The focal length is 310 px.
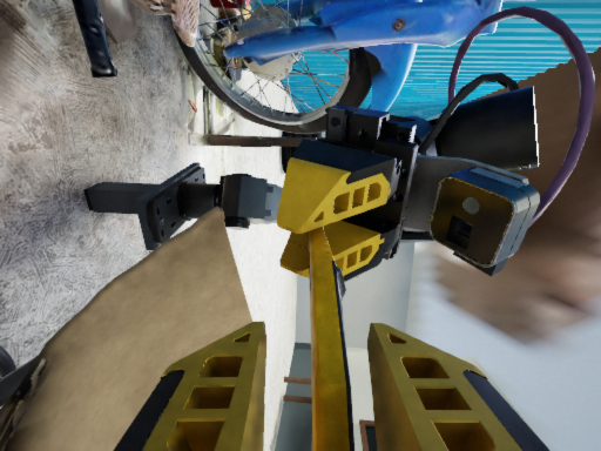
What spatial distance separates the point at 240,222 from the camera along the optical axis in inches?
19.39

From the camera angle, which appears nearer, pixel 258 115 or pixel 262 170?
pixel 258 115

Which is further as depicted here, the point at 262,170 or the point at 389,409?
the point at 262,170

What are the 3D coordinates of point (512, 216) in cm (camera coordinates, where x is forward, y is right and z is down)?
(14.4, 9.8, -0.4)

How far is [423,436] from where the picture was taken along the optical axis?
67 millimetres

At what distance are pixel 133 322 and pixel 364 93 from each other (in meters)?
0.69

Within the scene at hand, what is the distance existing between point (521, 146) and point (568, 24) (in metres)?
1.71

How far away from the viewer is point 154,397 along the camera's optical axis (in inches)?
3.06

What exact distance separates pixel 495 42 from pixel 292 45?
1.45 metres

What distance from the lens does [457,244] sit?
0.18 meters

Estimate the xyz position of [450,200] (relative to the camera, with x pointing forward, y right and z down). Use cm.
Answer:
(17.0, 8.2, -1.4)

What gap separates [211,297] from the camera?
27.2 centimetres

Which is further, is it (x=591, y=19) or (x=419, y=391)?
(x=591, y=19)

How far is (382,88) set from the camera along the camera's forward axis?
0.66m

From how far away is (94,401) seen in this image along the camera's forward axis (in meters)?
0.21

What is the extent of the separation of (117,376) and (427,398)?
0.23m

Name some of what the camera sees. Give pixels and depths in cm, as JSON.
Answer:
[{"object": "blue motorcycle", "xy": [371, 58], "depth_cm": 61.4}]

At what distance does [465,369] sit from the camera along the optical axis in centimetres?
8.8
